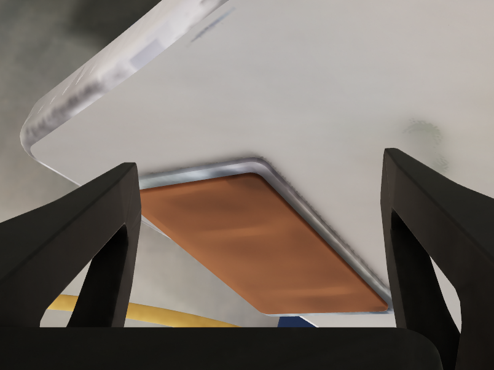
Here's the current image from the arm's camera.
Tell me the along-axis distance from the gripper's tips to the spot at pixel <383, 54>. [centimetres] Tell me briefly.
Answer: 25cm.
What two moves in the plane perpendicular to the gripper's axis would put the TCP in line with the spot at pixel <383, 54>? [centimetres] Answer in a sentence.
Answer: Go 6cm right and 8cm down.
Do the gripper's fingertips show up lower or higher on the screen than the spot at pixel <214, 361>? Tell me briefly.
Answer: In the frame, the gripper's fingertips appear higher than the spot at pixel <214, 361>.
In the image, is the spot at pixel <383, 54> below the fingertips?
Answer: No.
